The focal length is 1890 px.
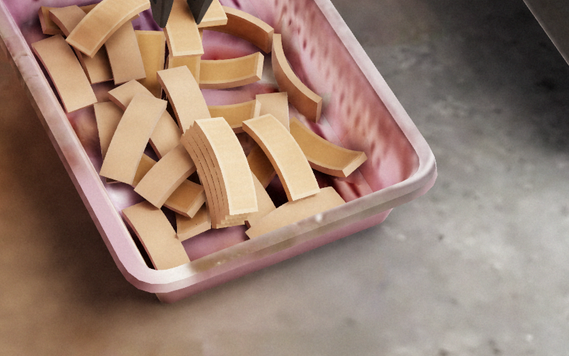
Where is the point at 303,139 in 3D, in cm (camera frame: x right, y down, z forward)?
(1.2, -2.5, 123.7)

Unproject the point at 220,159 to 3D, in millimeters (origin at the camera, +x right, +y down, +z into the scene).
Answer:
(-39, -11, 1167)

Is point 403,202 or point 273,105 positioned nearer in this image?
point 403,202

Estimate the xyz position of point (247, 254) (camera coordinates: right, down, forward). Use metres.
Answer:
(-0.022, 0.046, 1.117)

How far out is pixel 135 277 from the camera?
1105 mm

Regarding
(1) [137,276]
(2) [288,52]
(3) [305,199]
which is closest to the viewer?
(1) [137,276]

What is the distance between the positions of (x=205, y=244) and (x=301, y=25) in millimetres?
172

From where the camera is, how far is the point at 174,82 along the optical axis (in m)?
1.240

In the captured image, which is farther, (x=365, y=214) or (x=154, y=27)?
(x=154, y=27)

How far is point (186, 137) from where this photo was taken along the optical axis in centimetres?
119.2

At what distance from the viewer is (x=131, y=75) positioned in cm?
125.7

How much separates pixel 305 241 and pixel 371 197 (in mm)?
55

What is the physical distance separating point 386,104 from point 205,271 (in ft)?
0.561

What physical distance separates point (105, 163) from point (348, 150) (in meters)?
0.157

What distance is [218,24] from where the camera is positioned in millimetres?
1267

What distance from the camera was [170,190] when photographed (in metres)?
1.190

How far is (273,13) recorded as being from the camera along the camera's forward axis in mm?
1290

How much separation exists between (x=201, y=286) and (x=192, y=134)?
0.320 ft

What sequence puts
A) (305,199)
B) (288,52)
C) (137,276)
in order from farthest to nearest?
(288,52)
(305,199)
(137,276)

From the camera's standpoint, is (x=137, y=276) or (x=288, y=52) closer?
(x=137, y=276)

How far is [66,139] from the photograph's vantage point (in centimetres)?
116.7

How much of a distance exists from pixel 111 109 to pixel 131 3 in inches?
3.21

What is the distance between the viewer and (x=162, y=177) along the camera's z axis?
1195 mm
